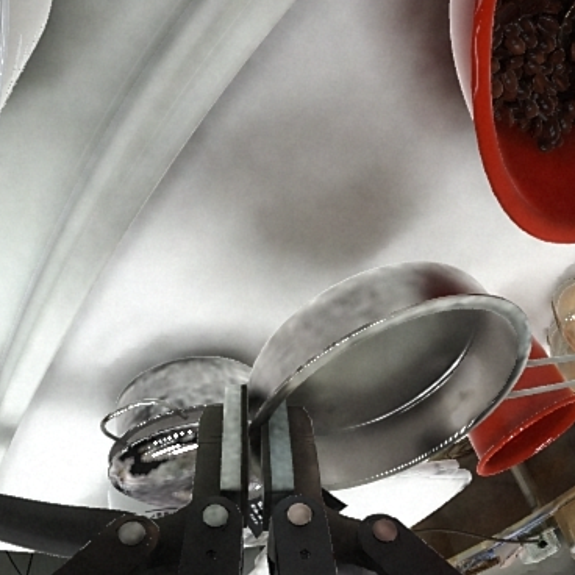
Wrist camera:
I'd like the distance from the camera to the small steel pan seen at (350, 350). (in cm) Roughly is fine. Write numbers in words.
Fourteen centimetres.
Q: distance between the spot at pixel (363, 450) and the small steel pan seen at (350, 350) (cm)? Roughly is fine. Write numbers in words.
Five centimetres.
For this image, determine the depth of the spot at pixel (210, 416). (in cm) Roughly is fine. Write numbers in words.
Twelve centimetres.
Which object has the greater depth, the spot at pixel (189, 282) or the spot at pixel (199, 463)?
The spot at pixel (189, 282).
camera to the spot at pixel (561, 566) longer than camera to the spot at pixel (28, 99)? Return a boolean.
True
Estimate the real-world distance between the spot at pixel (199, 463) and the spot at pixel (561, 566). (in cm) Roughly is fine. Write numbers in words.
One hundred forty-eight centimetres.
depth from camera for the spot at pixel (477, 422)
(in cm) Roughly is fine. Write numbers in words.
Fifteen centimetres.
